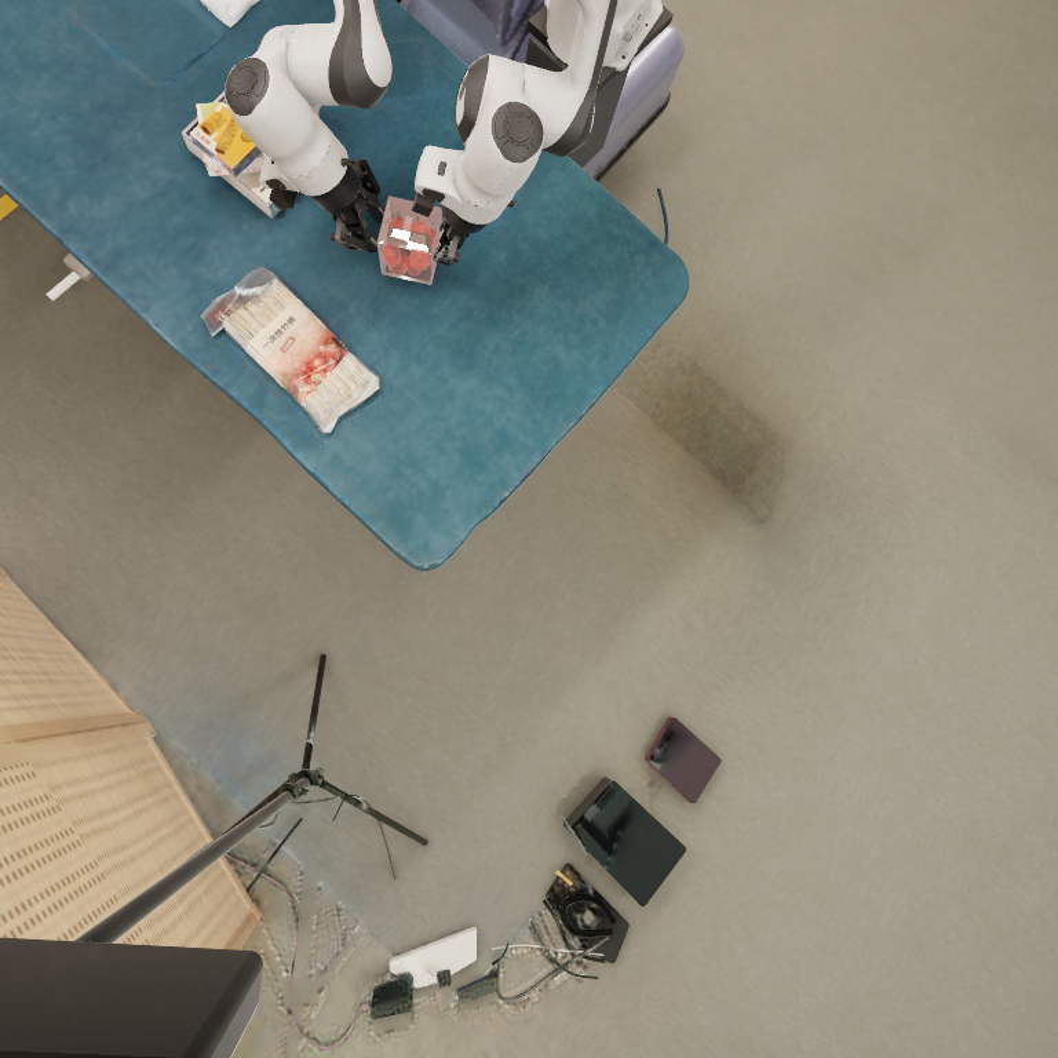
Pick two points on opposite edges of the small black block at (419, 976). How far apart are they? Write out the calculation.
Actual span ≈ 23.8 cm
Edge pixels: (372, 995), (476, 955)
Span in pixels = √((476 - 372)² + (995 - 955)²) = 111 px
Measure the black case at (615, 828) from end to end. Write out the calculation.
Actual span ≈ 24.4 cm
Edge pixels: (585, 799), (665, 878)
Span in pixels = √((665 - 585)² + (878 - 799)²) = 112 px
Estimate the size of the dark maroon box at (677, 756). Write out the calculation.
Actual span ≈ 15.7 cm
Edge pixels: (657, 737), (707, 783)
Span in pixels = √((707 - 657)² + (783 - 737)²) = 68 px
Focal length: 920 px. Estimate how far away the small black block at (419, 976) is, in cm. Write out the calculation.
Depth = focal length · actual span / span in pixels = 920 · 23.8 / 111 = 197.3 cm
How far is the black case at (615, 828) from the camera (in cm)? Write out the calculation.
Depth = focal length · actual span / span in pixels = 920 · 24.4 / 112 = 200.4 cm
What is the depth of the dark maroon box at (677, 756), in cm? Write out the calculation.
Depth = focal length · actual span / span in pixels = 920 · 15.7 / 68 = 212.4 cm
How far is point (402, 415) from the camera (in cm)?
149.2
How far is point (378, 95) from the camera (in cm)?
119.3
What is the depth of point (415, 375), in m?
1.505
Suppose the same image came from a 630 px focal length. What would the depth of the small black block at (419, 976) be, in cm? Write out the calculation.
Depth = focal length · actual span / span in pixels = 630 · 23.8 / 111 = 135.1 cm
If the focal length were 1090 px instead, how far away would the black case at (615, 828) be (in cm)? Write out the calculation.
Depth = focal length · actual span / span in pixels = 1090 · 24.4 / 112 = 237.5 cm
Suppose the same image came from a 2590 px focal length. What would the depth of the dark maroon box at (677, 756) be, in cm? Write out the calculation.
Depth = focal length · actual span / span in pixels = 2590 · 15.7 / 68 = 598.0 cm
